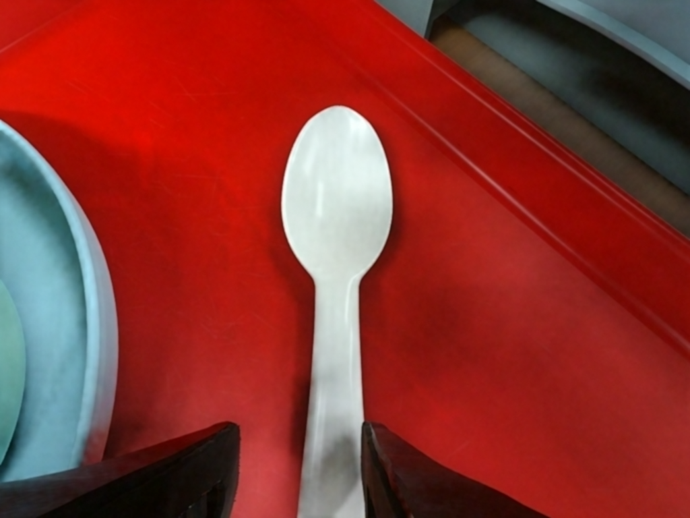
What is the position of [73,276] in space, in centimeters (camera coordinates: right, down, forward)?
(-8.2, 0.5, 9.9)

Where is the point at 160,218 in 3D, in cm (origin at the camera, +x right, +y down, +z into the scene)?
(-6.1, -1.3, 10.9)

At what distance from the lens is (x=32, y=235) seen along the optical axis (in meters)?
0.10

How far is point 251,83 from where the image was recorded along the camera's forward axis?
0.12 meters

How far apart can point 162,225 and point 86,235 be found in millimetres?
26

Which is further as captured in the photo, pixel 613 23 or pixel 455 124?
pixel 455 124

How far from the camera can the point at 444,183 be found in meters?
0.11

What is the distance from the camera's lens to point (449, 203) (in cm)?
10.6

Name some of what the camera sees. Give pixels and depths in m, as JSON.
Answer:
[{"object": "white spoon", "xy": [337, 186], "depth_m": 0.106}]

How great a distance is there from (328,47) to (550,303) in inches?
4.62

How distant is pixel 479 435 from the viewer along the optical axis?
0.09 meters

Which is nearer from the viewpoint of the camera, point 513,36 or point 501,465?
point 501,465

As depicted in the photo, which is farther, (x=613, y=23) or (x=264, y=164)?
(x=264, y=164)

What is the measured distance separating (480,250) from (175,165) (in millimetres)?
105

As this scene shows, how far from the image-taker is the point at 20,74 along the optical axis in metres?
0.13

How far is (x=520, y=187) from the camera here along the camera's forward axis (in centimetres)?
10.2

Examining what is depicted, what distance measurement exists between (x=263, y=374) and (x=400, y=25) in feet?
0.39

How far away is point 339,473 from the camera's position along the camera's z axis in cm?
7.8
